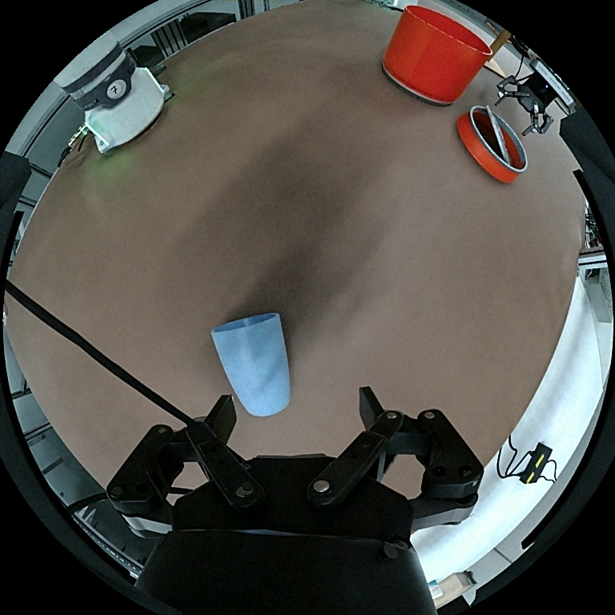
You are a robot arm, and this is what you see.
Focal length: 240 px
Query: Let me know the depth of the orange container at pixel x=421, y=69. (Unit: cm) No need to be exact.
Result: About 23 cm
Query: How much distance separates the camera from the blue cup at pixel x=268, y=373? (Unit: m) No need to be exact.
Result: About 0.23 m
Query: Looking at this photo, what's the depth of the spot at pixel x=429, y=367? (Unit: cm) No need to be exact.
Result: About 31 cm
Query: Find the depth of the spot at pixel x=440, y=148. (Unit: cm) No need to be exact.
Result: About 31 cm
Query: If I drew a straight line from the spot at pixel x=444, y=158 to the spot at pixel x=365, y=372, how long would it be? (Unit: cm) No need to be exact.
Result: About 38 cm
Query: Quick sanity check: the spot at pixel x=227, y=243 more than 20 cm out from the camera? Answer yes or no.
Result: Yes
